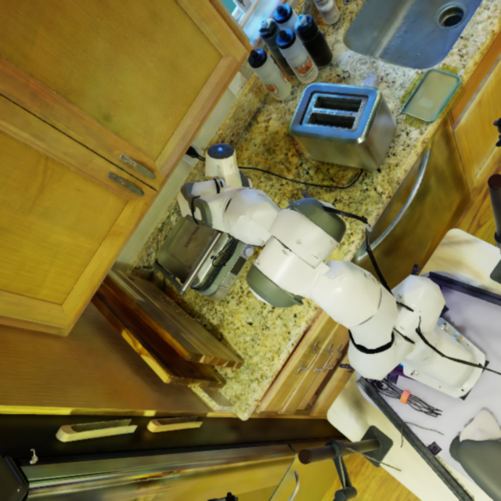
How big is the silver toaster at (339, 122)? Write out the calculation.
Real size ≈ 31.3 cm
Endpoints: (293, 114), (394, 132)
Size in the image = √((394 - 293)² + (132 - 114)²) = 103 px
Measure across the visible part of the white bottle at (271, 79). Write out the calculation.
Real size ≈ 7.3 cm
Endpoints: (264, 85), (281, 72)
Size in the image = √((281 - 264)² + (85 - 72)²) = 21 px
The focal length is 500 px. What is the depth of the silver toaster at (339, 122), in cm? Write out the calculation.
Distance from the camera = focal length · real size / size in the image = 500 · 31.3 / 103 = 151.9 cm
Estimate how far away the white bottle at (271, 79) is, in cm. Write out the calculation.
Distance from the camera = focal length · real size / size in the image = 500 · 7.3 / 21 = 173.8 cm
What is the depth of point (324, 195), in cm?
163.3
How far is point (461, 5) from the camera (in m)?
1.881
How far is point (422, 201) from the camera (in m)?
1.776
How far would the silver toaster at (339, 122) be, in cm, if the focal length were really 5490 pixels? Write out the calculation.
Distance from the camera = focal length · real size / size in the image = 5490 · 31.3 / 103 = 1668.3 cm
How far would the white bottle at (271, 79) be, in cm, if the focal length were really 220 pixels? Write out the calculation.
Distance from the camera = focal length · real size / size in the image = 220 · 7.3 / 21 = 76.5 cm
